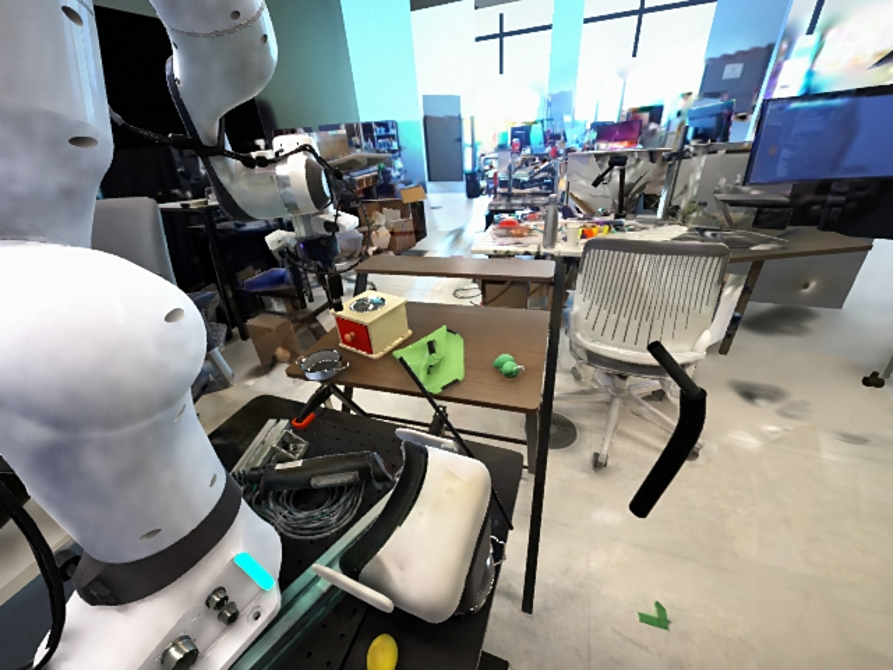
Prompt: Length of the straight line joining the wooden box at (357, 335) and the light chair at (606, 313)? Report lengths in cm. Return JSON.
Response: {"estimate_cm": 85.8}

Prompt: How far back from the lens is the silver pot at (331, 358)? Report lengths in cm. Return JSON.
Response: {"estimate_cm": 91.7}

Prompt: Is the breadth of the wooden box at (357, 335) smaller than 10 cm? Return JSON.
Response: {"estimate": false}

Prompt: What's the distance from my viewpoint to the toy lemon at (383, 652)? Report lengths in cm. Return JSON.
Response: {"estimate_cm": 36.5}

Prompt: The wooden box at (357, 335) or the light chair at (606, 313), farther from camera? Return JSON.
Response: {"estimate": "light chair"}

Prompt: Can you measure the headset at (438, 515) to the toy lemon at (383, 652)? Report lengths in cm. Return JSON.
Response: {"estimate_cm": 15.3}

